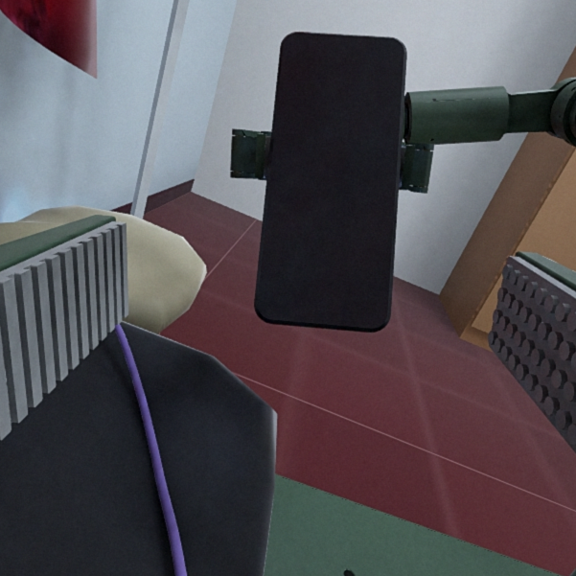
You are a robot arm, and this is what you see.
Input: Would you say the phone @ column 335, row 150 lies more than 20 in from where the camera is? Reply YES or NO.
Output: NO
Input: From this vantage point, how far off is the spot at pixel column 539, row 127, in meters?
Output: 0.571 m
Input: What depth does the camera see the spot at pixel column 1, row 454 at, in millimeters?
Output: 274 mm
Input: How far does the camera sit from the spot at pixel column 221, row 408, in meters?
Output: 0.386 m
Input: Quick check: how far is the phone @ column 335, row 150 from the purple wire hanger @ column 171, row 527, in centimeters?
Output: 22.1 cm
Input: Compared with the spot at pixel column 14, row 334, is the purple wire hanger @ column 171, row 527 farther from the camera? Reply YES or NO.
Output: YES
